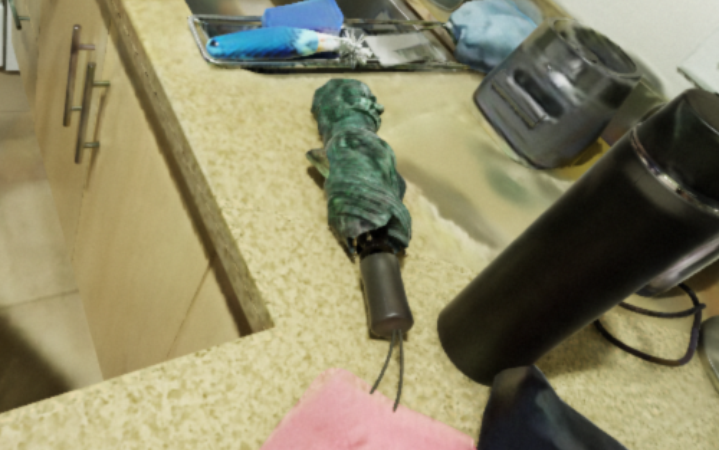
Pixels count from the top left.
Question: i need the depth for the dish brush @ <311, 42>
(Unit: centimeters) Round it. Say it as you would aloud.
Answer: sixty-two centimetres

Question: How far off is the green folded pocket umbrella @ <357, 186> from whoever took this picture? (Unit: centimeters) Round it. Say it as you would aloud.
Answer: forty-eight centimetres

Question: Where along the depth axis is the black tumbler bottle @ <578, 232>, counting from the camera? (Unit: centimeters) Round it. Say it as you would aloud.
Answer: thirty-six centimetres

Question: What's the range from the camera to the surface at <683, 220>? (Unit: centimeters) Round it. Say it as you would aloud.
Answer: thirty-three centimetres

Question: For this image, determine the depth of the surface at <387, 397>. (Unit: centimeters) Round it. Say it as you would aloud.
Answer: forty-two centimetres

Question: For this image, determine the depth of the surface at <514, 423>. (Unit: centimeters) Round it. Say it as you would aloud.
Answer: forty-two centimetres

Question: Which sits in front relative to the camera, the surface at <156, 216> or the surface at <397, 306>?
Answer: the surface at <397, 306>

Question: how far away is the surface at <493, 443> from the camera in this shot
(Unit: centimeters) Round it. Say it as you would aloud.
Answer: forty-one centimetres

